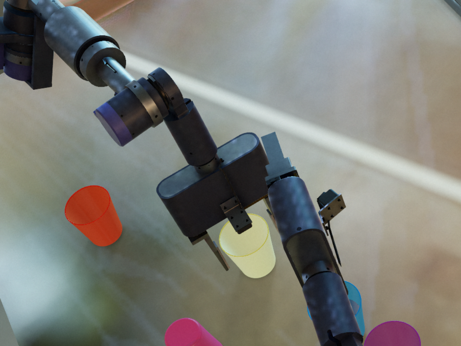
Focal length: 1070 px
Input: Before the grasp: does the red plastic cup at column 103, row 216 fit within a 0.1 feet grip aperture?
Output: No
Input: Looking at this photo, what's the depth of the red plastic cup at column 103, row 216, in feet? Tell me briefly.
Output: Close to 5.7 feet.
